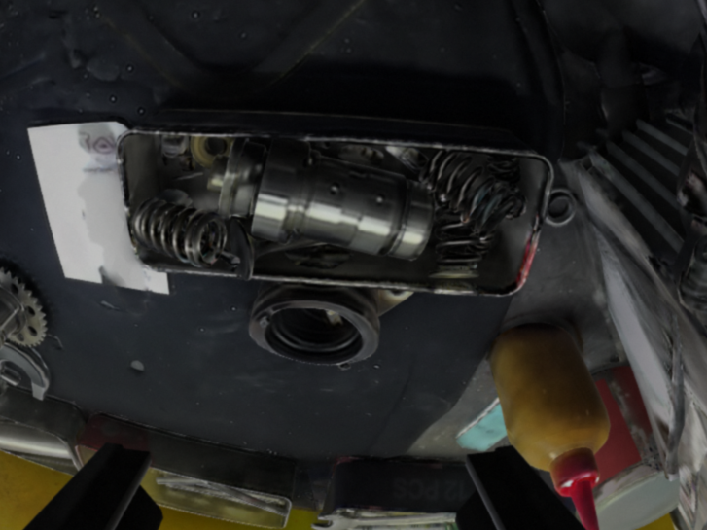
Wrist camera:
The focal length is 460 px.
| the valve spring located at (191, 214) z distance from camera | 17 cm. |
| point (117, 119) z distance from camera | 19 cm. |
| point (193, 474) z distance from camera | 29 cm. |
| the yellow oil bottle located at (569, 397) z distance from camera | 20 cm. |
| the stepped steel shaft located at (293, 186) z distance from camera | 16 cm. |
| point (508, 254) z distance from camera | 21 cm. |
